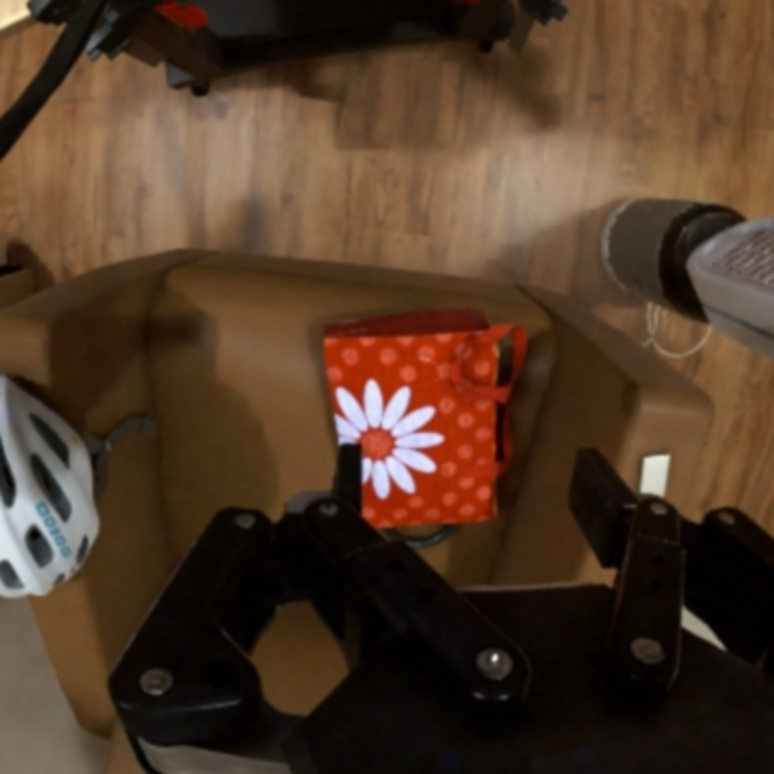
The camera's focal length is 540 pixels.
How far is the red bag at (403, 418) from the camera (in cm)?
69.5
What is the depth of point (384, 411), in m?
0.649
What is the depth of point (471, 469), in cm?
68.9
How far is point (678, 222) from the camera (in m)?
0.767
